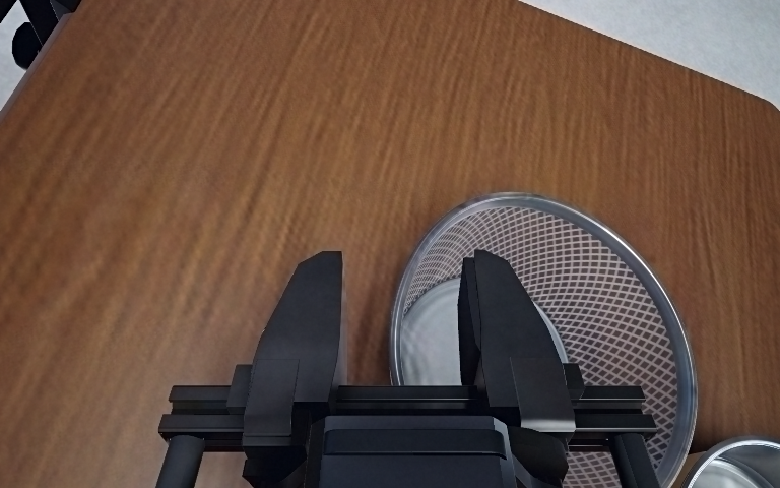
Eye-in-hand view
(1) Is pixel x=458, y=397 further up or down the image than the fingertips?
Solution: down
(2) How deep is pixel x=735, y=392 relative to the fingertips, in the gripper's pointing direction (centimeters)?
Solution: approximately 3.0 centimeters
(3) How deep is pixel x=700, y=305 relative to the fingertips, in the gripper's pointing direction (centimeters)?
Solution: approximately 6.8 centimeters
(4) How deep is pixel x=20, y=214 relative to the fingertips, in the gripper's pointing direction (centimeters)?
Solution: approximately 4.8 centimeters
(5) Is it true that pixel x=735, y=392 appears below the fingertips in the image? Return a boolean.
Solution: true
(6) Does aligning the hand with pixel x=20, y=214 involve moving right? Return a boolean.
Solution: false
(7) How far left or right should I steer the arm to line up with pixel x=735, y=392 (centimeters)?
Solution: 16.4 centimeters to the right
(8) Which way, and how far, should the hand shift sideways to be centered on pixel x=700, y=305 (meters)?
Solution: 0.156 meters to the right
